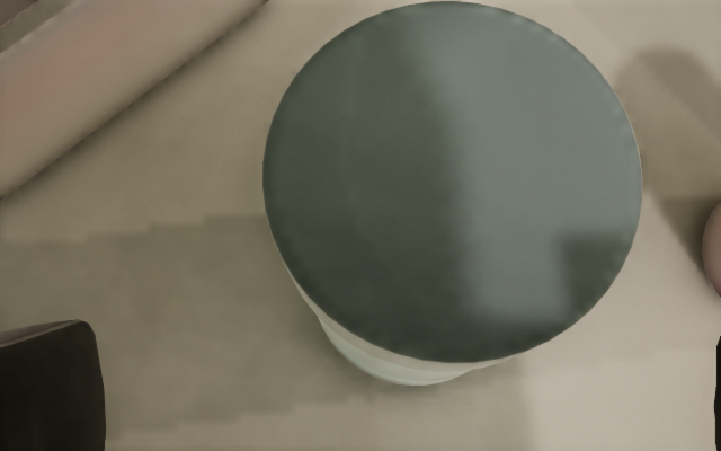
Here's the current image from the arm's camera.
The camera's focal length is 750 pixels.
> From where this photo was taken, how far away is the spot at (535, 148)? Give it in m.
0.082 m
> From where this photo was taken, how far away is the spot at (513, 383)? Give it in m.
0.144 m
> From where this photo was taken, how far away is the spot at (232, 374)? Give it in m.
0.145 m
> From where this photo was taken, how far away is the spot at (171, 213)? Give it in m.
0.153 m
